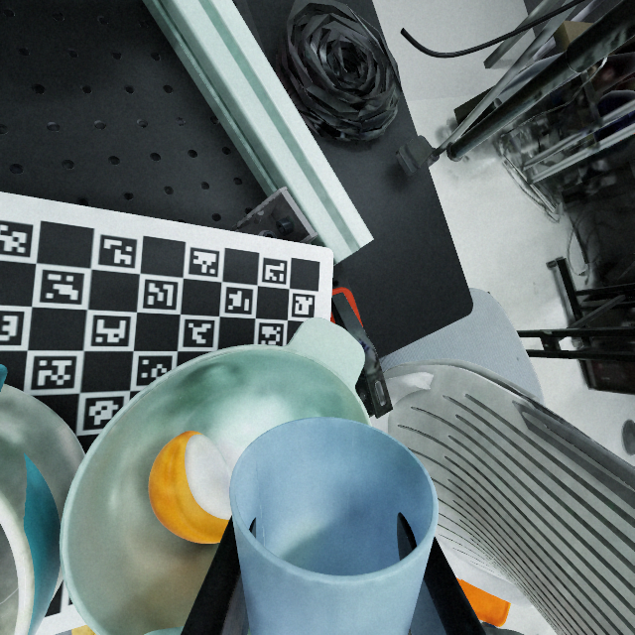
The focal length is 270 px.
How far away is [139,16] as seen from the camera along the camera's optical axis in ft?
0.641

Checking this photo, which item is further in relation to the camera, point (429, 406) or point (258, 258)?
point (429, 406)

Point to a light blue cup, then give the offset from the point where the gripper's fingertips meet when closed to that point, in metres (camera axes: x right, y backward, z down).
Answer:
[337, 475], offset (0.004, -0.011, -0.013)

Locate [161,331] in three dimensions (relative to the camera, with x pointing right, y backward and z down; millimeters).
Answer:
(-83, -140, 8)

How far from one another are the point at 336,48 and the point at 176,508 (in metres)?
0.349

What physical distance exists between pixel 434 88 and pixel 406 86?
19.8cm

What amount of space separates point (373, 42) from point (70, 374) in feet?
1.207

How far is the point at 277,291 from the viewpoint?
165mm

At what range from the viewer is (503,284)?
151.1 cm

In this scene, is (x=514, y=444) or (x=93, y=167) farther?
(x=514, y=444)

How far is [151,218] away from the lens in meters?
0.140

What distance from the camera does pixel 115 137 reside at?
0.596 feet

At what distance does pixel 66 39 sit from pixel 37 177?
0.329 ft

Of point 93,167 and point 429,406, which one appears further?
point 429,406

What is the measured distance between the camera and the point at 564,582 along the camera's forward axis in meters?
0.220

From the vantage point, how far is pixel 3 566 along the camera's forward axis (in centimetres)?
11.4

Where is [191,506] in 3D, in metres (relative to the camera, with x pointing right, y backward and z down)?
(-0.054, -0.115, 0.082)

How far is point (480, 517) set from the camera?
328 millimetres
